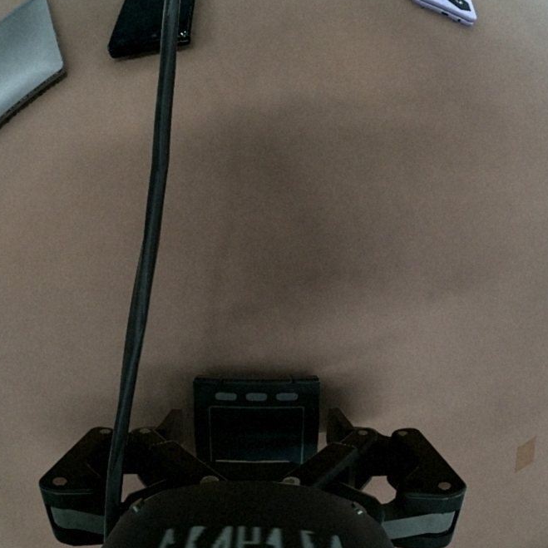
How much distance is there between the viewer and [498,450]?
0.600 feet

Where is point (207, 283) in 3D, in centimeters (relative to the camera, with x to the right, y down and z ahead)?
(-4.0, 0.6, 18.7)

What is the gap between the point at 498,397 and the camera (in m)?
0.187

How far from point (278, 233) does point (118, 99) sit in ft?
0.543

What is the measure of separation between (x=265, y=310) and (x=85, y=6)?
1.217 ft

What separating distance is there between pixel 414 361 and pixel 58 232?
260mm

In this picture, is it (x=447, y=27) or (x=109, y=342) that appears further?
(x=447, y=27)

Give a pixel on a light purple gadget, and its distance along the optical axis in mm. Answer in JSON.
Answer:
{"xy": [451, 4], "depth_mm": 206}

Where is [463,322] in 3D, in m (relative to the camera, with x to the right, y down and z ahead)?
(0.132, 0.034, 0.191)

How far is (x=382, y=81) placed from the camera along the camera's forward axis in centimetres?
20.7

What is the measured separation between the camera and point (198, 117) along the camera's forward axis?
19.7 cm

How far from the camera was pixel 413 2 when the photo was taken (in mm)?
222

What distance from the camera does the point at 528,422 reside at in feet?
0.610

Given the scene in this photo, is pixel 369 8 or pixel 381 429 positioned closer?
pixel 381 429

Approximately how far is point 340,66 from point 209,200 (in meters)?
0.151

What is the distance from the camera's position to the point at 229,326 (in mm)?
185

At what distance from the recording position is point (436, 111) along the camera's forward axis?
206 mm
